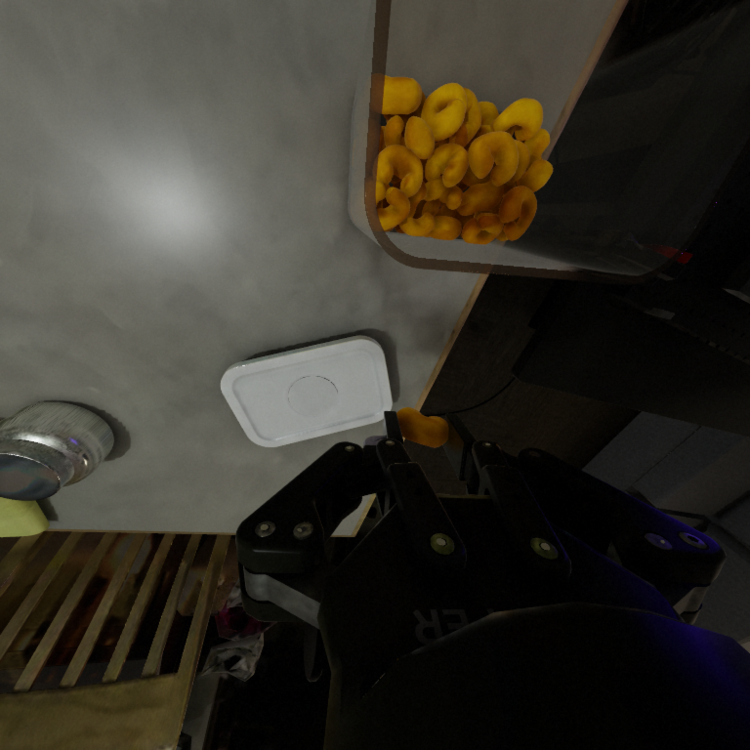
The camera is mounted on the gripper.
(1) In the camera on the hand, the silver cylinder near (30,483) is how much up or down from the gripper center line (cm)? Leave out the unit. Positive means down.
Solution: +8.0
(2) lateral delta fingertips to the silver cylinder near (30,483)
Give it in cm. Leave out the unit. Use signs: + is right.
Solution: -33.2
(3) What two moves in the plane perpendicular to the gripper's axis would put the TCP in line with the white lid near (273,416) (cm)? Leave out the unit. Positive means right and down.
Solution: [-13.3, +4.1]
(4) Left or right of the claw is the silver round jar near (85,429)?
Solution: left
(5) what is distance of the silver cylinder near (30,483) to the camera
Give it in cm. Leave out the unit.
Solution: 24.0
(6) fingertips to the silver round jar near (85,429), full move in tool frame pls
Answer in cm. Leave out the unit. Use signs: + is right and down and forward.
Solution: [-30.9, +4.5, +8.7]
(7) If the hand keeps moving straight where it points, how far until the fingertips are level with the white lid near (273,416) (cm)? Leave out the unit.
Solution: 10.8
